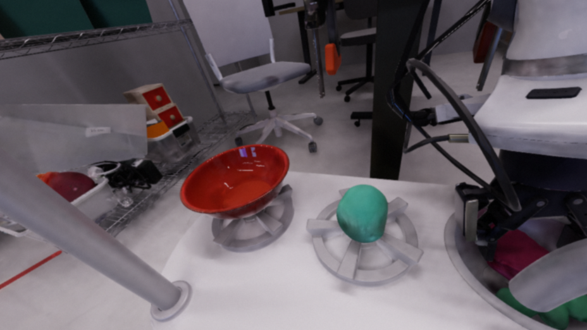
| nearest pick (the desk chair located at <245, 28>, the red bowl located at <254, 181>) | red bowl |
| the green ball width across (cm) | 5.9 |
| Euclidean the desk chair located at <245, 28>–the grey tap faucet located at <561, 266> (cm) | 163.7 |
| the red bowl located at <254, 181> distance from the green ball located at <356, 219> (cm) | 21.0 |
